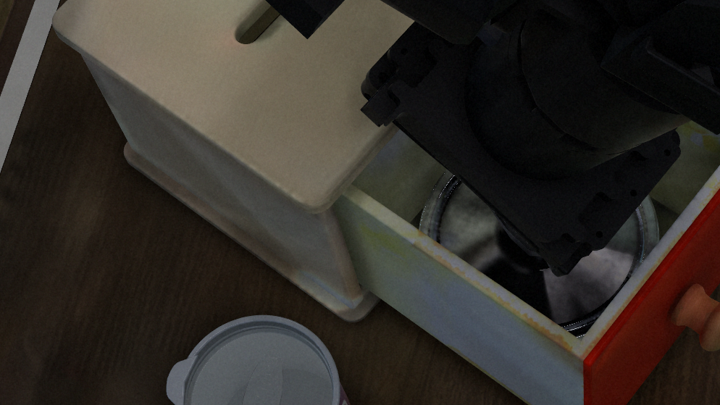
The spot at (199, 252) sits 0.65 meters from the camera.
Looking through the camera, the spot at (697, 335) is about 0.60 meters away.
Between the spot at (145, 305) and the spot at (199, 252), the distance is 0.03 meters.
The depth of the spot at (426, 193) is 0.62 meters.
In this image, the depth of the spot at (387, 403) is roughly 0.60 meters.
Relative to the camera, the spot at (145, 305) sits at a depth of 0.64 meters.
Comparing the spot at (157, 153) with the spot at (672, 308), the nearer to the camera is the spot at (672, 308).
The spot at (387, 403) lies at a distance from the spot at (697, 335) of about 0.13 meters.
